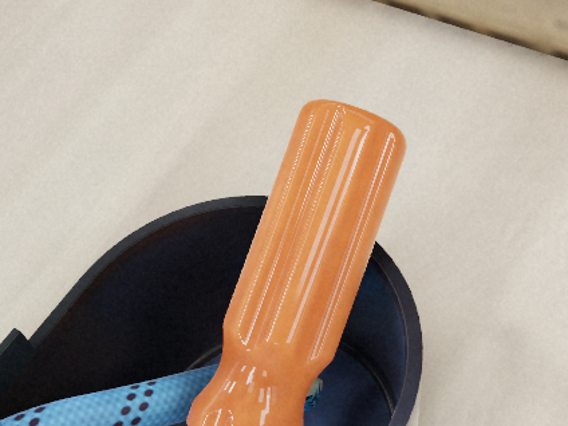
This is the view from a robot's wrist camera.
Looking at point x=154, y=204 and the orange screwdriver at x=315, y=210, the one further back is point x=154, y=204.
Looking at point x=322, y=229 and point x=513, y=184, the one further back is point x=513, y=184.
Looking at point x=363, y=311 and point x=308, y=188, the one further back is point x=363, y=311.
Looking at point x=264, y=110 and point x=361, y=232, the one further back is point x=264, y=110.
